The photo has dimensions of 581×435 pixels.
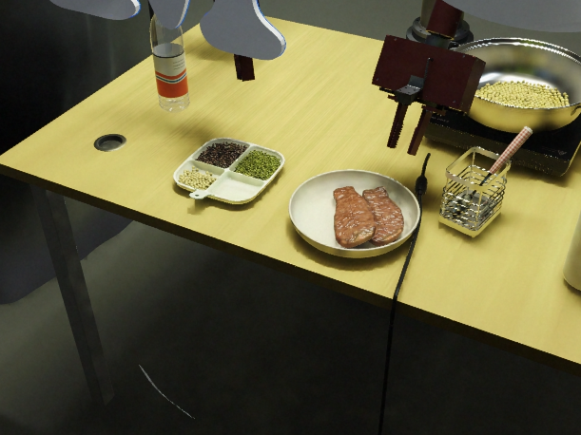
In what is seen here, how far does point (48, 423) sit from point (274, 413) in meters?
0.542

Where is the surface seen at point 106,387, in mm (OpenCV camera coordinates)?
(-445, 410, 1775)

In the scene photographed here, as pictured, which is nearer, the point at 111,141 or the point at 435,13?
the point at 435,13

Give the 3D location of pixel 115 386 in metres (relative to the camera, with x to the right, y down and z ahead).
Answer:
(-0.440, 0.425, 1.848)

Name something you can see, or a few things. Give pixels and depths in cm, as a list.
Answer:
- meat slice [353,223]: 115.0 cm
- silver wire basket [481,217]: 118.5 cm
- clear water bottle [163,39]: 136.5 cm
- silver steel pot [506,63]: 144.1 cm

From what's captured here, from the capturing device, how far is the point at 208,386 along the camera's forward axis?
184.4cm

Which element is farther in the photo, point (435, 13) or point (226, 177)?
point (226, 177)

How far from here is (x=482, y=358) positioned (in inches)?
74.86

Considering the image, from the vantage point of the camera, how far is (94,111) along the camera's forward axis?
147.6 centimetres

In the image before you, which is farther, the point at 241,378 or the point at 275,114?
the point at 241,378

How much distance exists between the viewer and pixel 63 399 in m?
1.819

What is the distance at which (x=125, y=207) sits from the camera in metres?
1.232

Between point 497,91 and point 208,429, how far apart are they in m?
1.016

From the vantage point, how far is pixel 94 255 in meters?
2.238

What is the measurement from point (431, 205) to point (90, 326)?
2.770 ft

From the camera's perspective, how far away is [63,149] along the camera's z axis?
136.8 cm

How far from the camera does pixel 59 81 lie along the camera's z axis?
1.727 meters

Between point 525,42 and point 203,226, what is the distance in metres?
0.739
